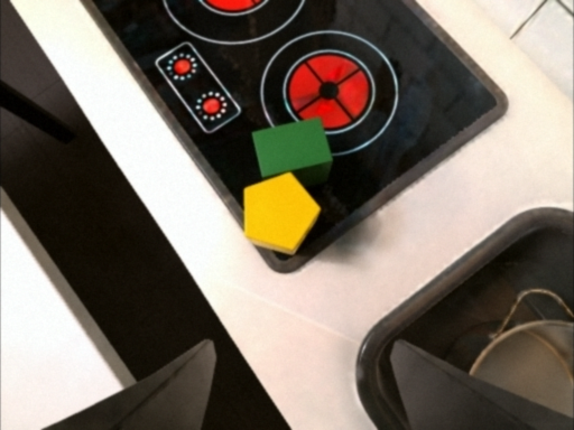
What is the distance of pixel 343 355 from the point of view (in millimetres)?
190

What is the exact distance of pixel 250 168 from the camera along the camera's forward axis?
20.8 centimetres

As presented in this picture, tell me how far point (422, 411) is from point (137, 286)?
0.770 metres

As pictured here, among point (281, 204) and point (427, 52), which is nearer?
point (281, 204)

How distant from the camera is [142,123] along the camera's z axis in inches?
8.67

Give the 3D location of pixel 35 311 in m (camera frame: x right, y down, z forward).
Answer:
(-0.241, 0.093, 0.309)

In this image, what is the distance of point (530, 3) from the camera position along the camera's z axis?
20.4cm

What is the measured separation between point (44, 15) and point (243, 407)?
73.4 centimetres

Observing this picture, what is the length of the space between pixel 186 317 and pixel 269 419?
285 millimetres

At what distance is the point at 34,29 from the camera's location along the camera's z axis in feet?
0.774

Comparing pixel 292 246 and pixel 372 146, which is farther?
pixel 372 146

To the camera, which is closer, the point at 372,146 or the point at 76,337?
the point at 372,146

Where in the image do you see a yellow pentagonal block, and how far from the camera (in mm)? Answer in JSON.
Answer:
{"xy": [270, 226], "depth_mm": 161}

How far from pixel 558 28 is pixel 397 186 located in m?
0.138

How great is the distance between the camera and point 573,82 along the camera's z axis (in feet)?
0.689

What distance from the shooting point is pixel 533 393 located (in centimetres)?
24.0

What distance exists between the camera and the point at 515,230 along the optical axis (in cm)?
19.7

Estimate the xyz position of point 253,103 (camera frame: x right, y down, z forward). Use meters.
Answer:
(-0.022, -0.075, 0.217)

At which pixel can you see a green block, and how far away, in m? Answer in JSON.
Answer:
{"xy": [315, 158], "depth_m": 0.168}
